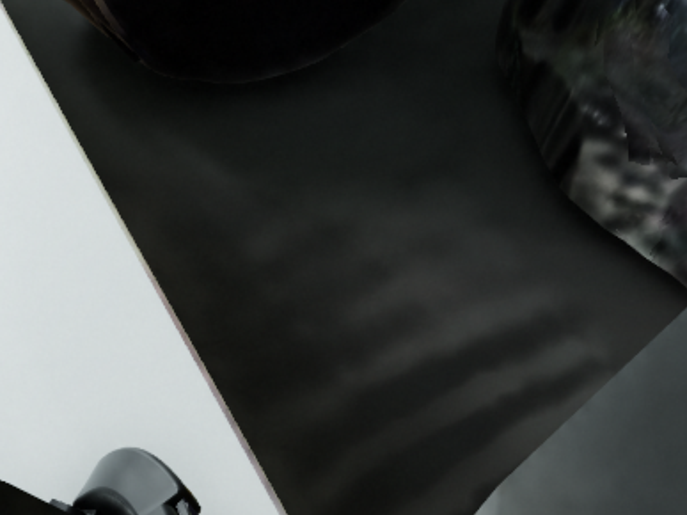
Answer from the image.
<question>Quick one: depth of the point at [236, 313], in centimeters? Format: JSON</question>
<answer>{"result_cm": 46.1}</answer>
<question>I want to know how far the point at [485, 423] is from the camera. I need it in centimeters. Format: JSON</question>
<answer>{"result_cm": 40.0}</answer>
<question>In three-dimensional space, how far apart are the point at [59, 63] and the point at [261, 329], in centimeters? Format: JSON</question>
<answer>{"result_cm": 36.1}</answer>
